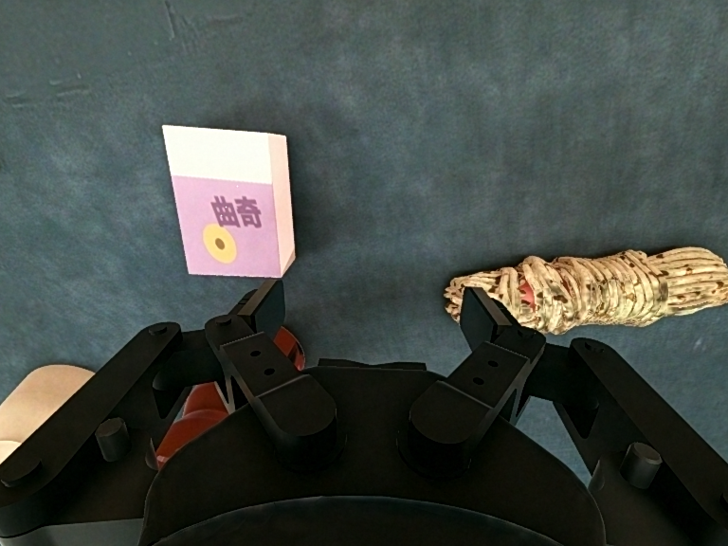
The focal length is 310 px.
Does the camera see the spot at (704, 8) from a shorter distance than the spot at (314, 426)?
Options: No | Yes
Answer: No
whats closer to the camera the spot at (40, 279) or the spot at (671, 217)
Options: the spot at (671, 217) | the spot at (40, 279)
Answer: the spot at (671, 217)
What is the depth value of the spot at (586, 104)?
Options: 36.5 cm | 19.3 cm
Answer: 19.3 cm
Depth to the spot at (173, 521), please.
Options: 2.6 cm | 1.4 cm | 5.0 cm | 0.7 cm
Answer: 5.0 cm
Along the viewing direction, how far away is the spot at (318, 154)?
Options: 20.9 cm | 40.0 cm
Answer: 20.9 cm
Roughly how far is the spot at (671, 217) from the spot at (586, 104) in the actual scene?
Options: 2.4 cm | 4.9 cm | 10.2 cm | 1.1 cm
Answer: 10.2 cm
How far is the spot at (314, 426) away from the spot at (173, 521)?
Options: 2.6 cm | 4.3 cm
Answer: 2.6 cm
